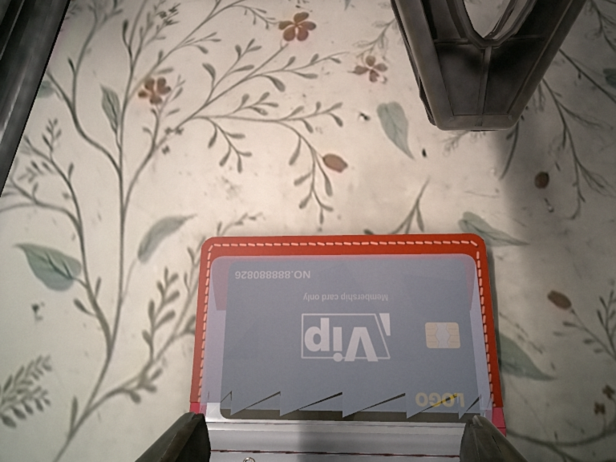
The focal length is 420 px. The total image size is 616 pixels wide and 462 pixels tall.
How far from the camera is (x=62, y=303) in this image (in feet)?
0.553

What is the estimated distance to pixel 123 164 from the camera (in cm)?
19.2

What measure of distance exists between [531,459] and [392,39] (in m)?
0.185

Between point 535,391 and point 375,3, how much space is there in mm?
192

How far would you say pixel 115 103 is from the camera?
0.677 ft

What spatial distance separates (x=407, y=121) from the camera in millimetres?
190

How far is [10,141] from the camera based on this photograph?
21.2cm

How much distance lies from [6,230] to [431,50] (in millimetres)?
189

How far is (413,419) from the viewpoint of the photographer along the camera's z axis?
138 millimetres

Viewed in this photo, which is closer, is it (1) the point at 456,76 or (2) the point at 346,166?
(1) the point at 456,76

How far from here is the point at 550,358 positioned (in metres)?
0.148

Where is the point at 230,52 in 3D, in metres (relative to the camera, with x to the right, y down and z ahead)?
(-0.039, -0.090, 0.214)

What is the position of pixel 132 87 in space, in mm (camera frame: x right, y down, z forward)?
(-86, -71, 209)

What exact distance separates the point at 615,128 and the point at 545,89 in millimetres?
33

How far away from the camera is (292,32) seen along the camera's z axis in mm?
216

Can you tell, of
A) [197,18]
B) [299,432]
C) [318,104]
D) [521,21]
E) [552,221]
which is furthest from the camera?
[197,18]

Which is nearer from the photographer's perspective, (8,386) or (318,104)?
(8,386)

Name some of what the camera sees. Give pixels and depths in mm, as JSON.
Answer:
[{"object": "grey card", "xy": [426, 416], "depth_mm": 138}, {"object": "red card holder", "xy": [348, 305], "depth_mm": 150}]
